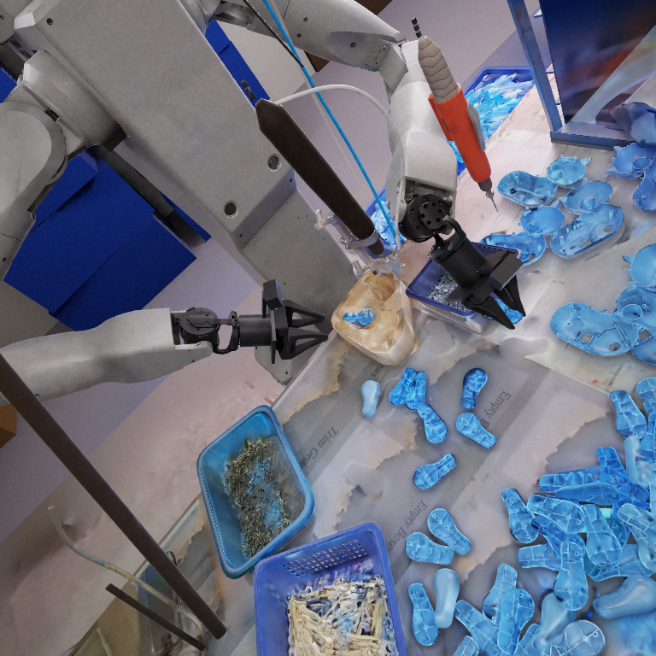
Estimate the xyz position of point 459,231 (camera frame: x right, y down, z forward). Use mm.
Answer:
(187, -137, 726)

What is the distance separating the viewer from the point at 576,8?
35.25 inches

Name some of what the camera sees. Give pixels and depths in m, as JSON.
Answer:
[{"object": "blue plastic shell", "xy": [598, 319], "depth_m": 0.775}, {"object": "dark blue screw box", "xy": [430, 272], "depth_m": 0.961}]

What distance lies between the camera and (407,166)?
0.76m

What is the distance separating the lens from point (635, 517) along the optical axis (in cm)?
60.4

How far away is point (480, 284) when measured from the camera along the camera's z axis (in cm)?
74.3

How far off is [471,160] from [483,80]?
1.20 metres

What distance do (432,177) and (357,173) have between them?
1.86m

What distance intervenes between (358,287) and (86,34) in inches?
23.99

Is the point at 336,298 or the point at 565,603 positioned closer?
the point at 565,603

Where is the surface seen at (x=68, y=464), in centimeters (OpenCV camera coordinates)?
(-29.6, 15.6, 58.1)

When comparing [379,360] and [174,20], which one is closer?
[174,20]

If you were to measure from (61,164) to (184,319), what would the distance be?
0.31 m

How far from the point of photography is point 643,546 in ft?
1.95

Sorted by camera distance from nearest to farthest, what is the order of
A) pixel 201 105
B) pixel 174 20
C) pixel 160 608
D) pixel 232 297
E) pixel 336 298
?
1. pixel 174 20
2. pixel 201 105
3. pixel 160 608
4. pixel 336 298
5. pixel 232 297

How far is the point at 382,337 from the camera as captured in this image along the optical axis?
958 millimetres

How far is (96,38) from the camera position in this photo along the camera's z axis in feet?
2.31

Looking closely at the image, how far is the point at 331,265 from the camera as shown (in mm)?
1202
